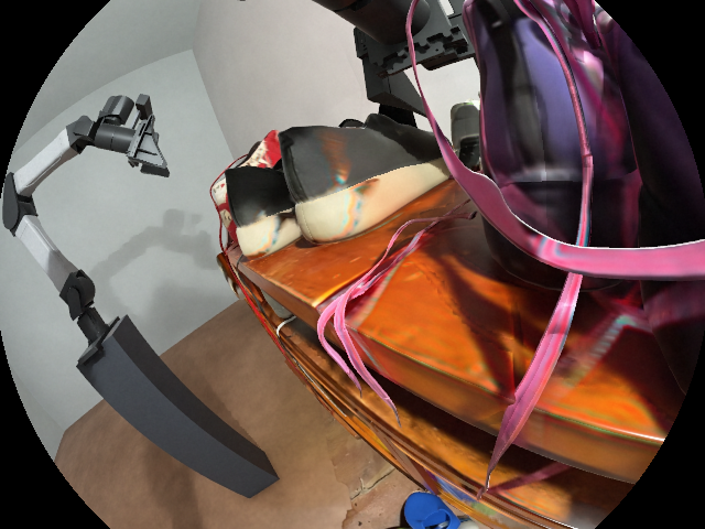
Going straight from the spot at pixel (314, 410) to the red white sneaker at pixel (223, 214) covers 29.3 inches.
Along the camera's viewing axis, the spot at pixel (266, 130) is 47.6 inches out.
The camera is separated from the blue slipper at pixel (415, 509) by 14.0 inches.
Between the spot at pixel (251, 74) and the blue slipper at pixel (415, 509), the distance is 73.0 inches.
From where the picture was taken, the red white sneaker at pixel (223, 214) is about 17.0 inches away.
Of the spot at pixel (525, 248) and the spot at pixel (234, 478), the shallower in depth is the spot at pixel (525, 248).
